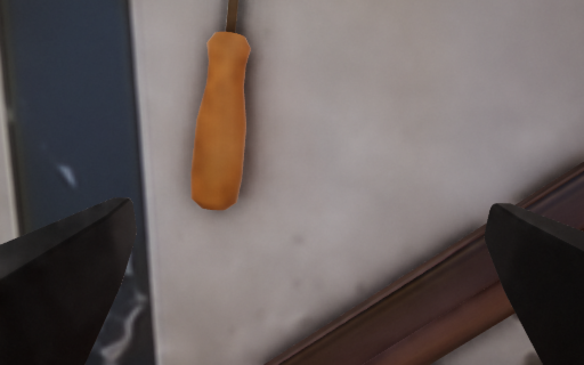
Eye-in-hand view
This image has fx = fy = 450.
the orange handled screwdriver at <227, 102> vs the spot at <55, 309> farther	the orange handled screwdriver at <227, 102>
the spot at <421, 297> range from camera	26.5 centimetres
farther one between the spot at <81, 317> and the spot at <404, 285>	the spot at <404, 285>
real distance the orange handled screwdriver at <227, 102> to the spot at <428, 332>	17.9 centimetres
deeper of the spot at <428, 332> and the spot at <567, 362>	the spot at <428, 332>
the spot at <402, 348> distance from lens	27.1 centimetres
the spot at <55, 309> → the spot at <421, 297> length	22.5 centimetres
